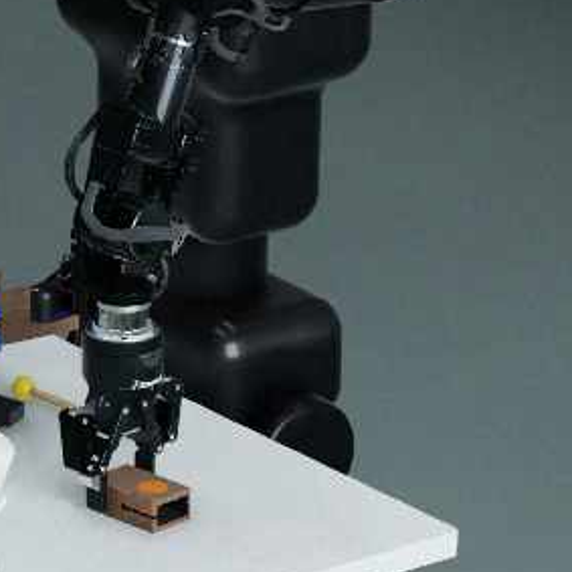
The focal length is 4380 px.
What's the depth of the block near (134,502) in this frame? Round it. 4.0 m
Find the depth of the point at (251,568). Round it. 3.9 m
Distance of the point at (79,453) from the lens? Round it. 4.0 m
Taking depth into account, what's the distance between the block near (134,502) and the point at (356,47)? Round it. 0.6 m
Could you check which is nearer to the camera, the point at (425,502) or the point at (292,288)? the point at (292,288)
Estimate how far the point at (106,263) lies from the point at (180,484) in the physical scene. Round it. 0.2 m
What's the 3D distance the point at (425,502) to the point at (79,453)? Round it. 2.1 m
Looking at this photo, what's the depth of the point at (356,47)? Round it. 4.3 m
